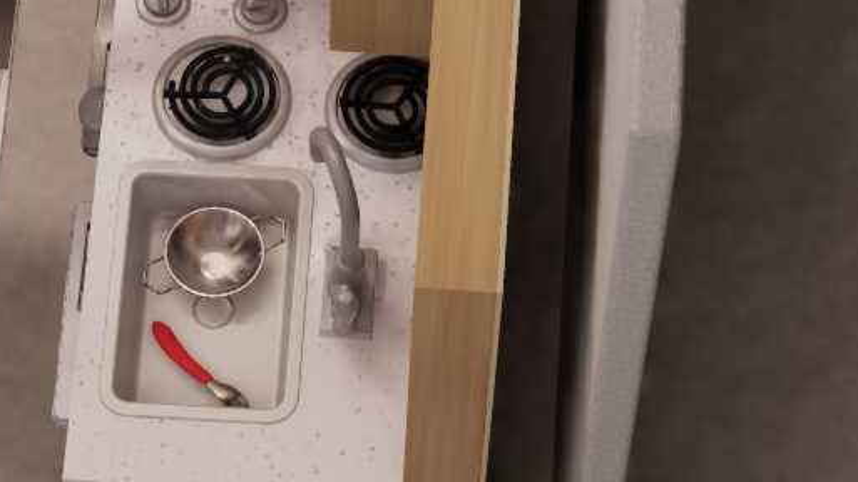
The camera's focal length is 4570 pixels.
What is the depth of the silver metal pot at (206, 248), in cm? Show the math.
Physical size ≈ 8.9 cm
Edge pixels: (211, 297), (217, 207)
Size in the image = sqrt((217 - 211)^2 + (297 - 207)^2) = 90 px
Depth = focal length * physical size / size in the image = 4570 * 8.9 / 90 = 451.9 cm
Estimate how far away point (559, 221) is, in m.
5.053
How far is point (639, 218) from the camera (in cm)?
353.1
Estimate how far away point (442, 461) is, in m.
4.139
